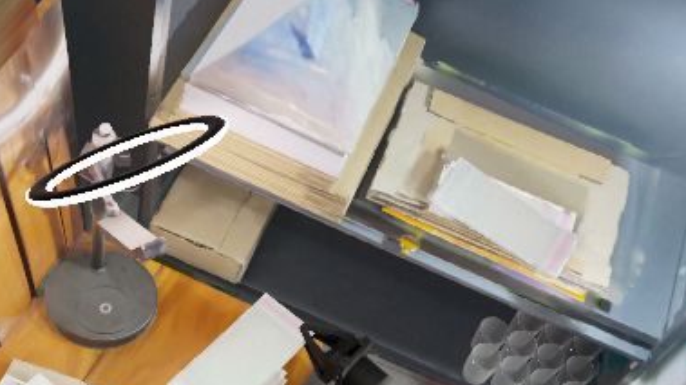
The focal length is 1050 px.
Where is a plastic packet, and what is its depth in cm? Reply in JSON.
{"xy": [247, 338], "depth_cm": 150.9}
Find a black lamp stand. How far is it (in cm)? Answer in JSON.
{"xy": [113, 286], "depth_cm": 159.8}
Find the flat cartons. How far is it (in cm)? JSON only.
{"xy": [314, 196], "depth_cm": 141.9}
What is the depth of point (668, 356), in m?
1.603
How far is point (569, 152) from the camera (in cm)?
157.1
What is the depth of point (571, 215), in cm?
150.6
